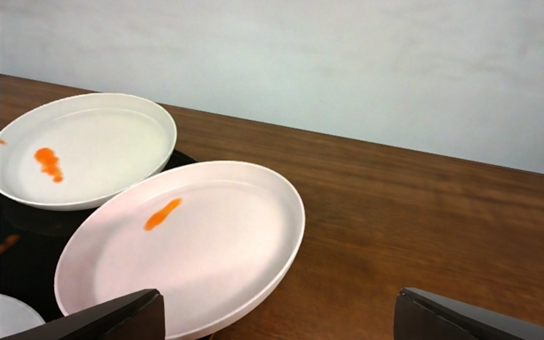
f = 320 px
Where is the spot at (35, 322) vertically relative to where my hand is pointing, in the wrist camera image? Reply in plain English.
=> Moving 8.0 centimeters down aligns it.
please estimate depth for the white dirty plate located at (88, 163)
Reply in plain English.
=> Its depth is about 35.1 centimeters.
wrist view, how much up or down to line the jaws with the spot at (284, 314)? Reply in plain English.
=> Target offset 10.4 centimeters down.
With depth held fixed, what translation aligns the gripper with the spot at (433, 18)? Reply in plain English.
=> Move the gripper 19.9 centimeters to the right and 15.2 centimeters up.
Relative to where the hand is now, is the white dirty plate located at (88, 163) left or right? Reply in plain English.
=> Left for the white dirty plate located at (88, 163).
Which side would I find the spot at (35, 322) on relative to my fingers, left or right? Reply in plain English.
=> Left, as far as I can tell.
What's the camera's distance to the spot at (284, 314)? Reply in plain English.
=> Depth: 23.9 centimeters.
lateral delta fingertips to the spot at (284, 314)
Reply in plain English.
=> It's 0.7 centimeters to the right.
